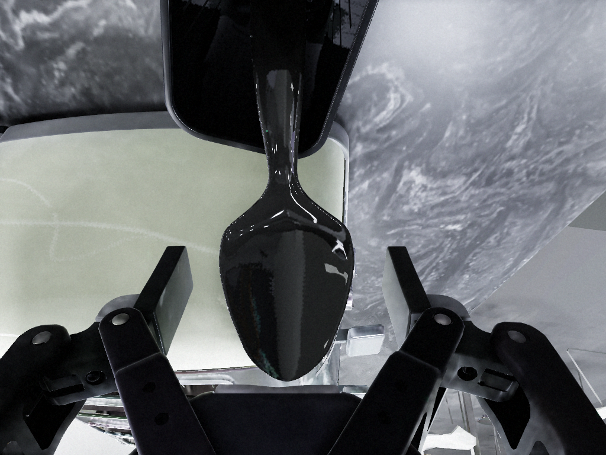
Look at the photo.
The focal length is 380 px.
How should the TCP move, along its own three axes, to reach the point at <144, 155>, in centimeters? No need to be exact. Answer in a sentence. In the end effector's own frame, reaching the point at <144, 155> takes a move of 9 cm to the left, 1 cm up and 9 cm forward.
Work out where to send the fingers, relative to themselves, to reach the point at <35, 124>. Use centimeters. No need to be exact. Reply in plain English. Approximately 18 cm to the left, 2 cm up and 13 cm forward.
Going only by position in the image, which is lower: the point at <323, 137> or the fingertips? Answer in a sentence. In the image, the fingertips appear lower than the point at <323, 137>.
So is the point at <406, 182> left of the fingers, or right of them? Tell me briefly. Hmm, right.
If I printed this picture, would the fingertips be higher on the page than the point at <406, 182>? No.
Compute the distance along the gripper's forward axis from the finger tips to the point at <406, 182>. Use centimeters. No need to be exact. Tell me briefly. Approximately 16 cm.
